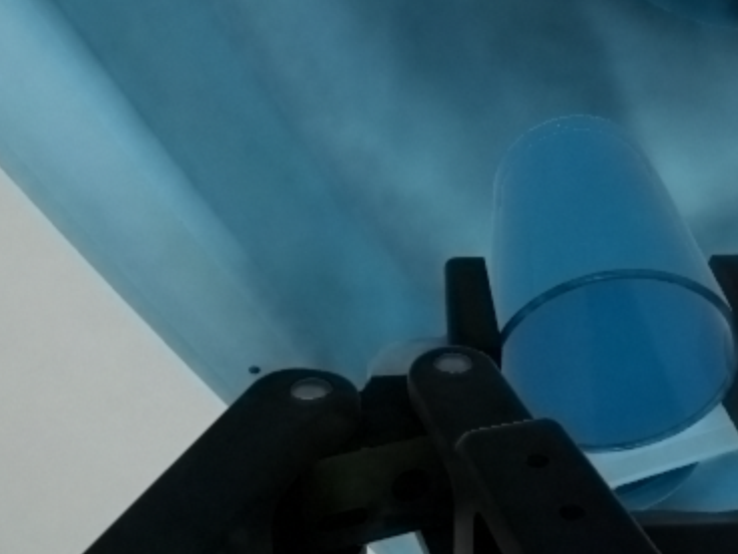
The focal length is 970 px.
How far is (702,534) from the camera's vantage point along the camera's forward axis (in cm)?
9.4

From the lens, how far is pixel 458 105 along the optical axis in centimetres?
22.2

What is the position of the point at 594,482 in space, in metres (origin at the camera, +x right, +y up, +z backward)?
(0.022, -0.020, -0.092)

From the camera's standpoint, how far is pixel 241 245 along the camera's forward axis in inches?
6.88

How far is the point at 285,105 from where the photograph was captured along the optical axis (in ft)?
0.705

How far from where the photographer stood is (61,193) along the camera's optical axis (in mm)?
166

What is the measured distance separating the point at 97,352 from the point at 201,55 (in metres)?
0.167

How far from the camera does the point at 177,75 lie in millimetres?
175

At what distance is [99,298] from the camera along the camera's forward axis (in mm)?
314

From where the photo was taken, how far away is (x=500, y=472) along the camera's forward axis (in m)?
0.095

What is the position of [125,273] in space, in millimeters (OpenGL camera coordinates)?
(-42, 0, -176)

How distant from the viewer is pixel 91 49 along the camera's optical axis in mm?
152

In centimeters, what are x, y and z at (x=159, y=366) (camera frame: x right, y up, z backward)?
(-6.9, -3.0, -33.2)
